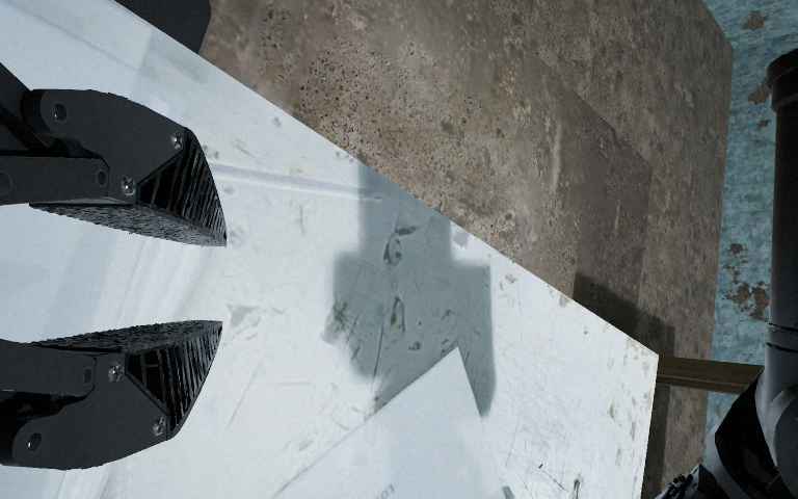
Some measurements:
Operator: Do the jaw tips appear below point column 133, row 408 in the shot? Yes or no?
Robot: no
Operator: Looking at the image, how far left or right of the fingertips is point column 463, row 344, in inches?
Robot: right: 3.3 in
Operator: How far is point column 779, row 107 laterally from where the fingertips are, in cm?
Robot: right: 25.6 cm
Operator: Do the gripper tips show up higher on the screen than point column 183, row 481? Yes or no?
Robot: yes
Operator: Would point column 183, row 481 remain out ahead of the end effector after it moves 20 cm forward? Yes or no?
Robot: no
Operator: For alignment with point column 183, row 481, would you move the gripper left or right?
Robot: left
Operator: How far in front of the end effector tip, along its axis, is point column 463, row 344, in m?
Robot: 0.250 m
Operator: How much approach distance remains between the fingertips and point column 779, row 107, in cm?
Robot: 13.0 cm
